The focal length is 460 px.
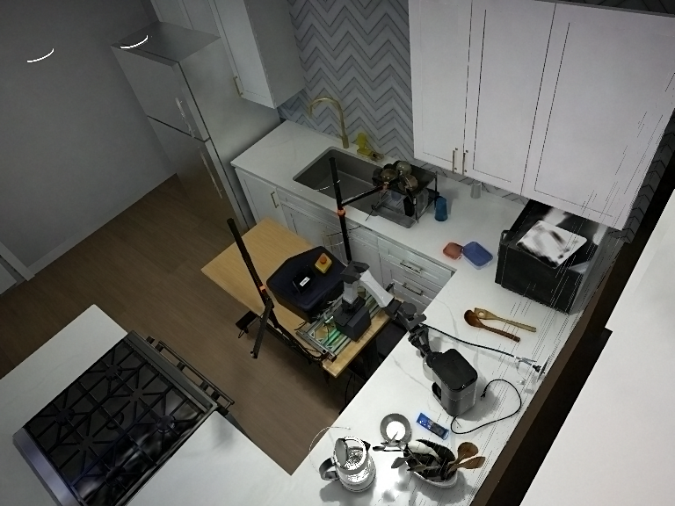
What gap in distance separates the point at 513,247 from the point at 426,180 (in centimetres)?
74.8

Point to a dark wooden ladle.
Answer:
[471, 315]

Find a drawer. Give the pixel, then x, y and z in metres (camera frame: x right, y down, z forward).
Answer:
[422, 293], at (0.548, 0.264, 3.003)

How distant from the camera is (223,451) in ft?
6.842

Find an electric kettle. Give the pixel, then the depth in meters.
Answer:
(356, 451), 1.920 meters

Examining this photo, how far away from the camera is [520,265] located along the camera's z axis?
2.223m

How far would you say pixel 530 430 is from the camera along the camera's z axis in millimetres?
2815

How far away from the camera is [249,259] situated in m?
2.204

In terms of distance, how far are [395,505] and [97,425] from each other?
4.848 ft

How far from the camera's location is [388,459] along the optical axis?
195.4 centimetres

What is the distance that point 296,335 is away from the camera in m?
2.640

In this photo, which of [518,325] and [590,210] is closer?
[590,210]

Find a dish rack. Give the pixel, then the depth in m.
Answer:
(395, 210), 2.914 m

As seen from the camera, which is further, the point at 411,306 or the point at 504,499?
the point at 504,499

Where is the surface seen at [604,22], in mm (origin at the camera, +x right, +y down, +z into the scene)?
(920, -795, 1602)

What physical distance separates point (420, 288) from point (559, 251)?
103.4 cm

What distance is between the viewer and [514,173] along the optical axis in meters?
2.273

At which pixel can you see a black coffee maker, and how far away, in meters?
(453, 384), 1.865 meters

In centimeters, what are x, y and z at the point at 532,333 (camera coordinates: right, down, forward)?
(93.6, 38.7, 223.6)

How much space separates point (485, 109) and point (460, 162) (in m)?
0.358

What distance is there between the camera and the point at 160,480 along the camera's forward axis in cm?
204.3

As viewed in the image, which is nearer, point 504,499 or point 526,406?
point 526,406
